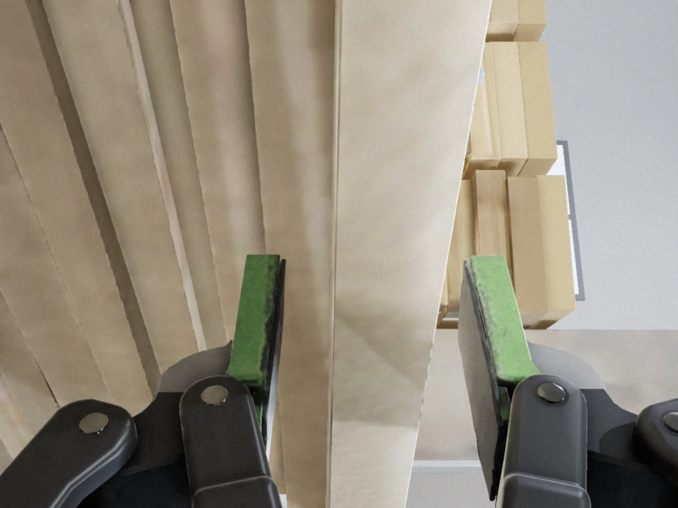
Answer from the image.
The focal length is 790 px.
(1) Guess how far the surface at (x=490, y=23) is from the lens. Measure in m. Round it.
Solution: About 2.0 m.
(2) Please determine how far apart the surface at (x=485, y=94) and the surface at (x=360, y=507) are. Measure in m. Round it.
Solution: They're about 1.8 m apart.
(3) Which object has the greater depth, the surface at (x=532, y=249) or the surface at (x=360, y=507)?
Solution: The surface at (x=532, y=249) is more distant.
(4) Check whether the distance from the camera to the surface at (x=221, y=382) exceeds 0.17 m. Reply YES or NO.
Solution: NO
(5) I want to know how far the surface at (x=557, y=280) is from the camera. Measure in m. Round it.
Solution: Looks like 1.8 m.
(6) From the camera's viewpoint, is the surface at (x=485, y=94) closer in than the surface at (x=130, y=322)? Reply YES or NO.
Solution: NO
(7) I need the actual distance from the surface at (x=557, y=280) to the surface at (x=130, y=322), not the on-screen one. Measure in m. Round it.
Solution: The distance is about 1.6 m.
